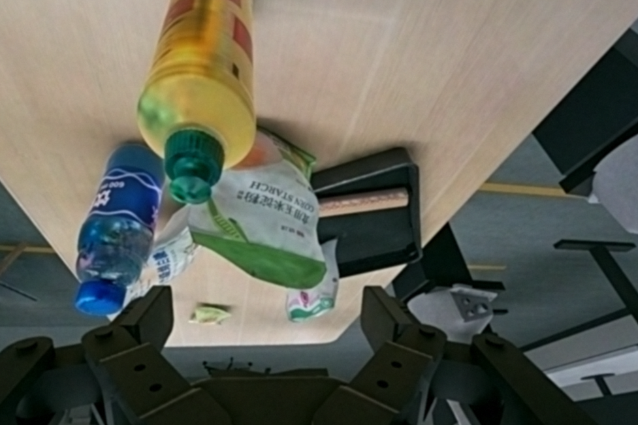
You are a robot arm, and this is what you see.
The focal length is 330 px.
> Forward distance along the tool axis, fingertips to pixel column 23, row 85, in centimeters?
24.0 cm
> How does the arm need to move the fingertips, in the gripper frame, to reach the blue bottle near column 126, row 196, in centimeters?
left 15.2 cm, up 2.1 cm and forward 22.0 cm
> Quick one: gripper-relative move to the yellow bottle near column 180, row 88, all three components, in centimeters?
left 3.9 cm, up 9.4 cm and forward 2.4 cm
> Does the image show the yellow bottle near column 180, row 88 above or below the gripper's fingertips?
above
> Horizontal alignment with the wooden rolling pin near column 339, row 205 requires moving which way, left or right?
right
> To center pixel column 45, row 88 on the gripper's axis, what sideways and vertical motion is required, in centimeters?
left 22.9 cm and up 13.0 cm
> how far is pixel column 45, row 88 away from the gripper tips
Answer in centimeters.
35.8 cm
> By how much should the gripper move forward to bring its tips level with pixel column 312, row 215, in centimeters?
23.2 cm
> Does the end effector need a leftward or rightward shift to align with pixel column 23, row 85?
left
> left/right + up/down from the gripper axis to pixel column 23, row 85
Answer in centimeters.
left 24.8 cm and up 13.2 cm
